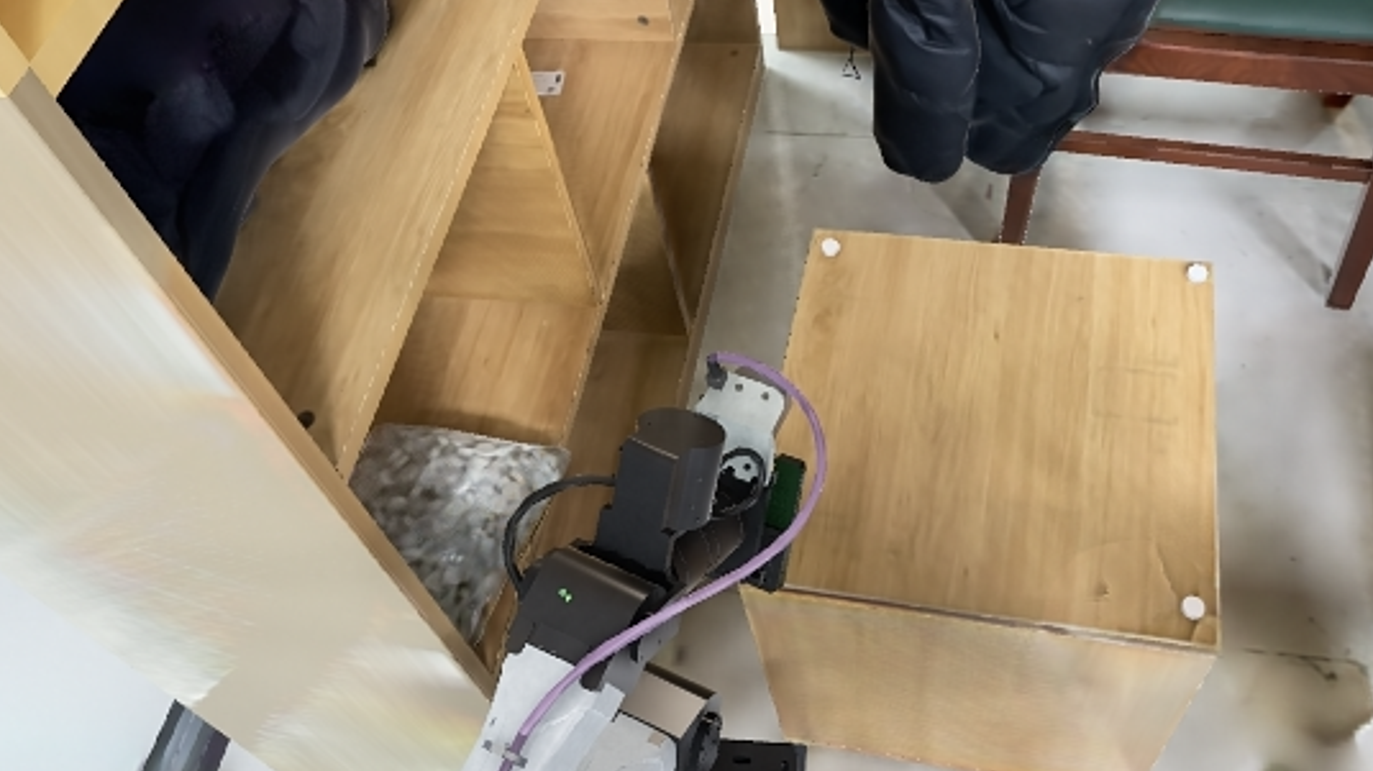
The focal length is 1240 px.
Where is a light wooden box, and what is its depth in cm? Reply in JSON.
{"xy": [1043, 380], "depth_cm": 111.8}
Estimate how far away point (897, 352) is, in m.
1.154
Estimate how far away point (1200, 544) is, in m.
1.013
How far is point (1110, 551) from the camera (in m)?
1.018
